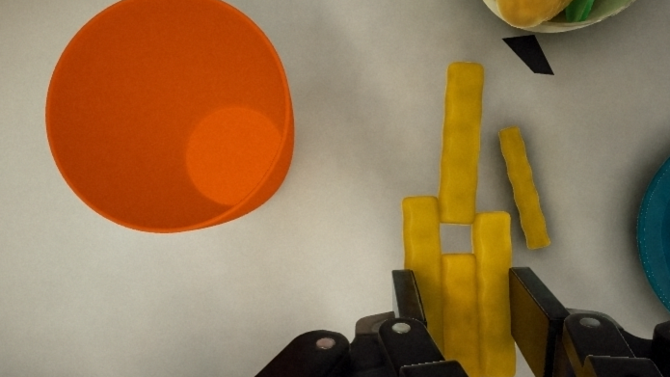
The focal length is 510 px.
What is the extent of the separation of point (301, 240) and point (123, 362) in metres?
0.100

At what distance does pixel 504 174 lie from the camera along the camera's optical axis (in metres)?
0.233

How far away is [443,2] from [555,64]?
5.9 centimetres

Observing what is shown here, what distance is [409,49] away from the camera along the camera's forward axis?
0.243 m

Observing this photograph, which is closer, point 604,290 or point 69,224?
point 604,290

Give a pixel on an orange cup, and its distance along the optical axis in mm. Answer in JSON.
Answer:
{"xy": [140, 123], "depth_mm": 213}

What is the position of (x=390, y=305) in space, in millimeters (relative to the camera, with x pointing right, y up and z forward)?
(26, -54, 230)

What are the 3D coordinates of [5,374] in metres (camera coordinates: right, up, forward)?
(-0.154, -0.087, 0.240)

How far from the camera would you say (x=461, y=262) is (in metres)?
0.163

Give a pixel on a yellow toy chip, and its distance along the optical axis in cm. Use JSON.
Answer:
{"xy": [496, 253], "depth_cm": 16.3}

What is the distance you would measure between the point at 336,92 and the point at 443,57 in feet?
0.172

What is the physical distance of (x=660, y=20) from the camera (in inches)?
9.25

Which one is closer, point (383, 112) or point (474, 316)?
point (474, 316)

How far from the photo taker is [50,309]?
24.2 centimetres

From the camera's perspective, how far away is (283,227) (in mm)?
238

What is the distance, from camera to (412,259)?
165 millimetres

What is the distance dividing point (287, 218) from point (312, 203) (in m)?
0.013

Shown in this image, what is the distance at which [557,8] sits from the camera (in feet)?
0.649

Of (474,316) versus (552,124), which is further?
(552,124)
